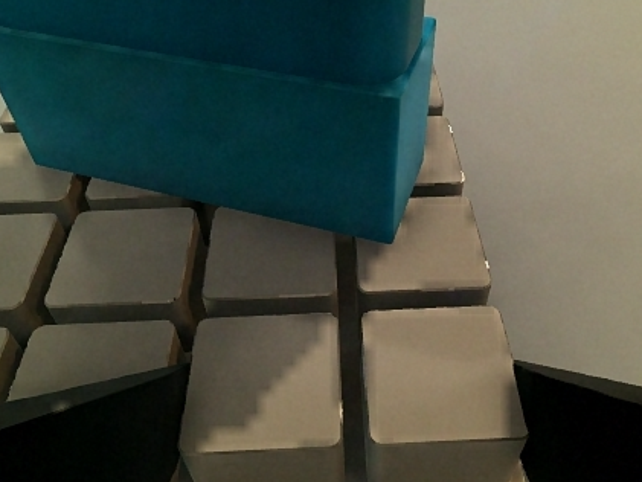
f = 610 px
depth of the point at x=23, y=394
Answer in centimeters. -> 11.2
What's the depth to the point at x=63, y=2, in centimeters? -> 11.8
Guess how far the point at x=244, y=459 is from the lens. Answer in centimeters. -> 10.5
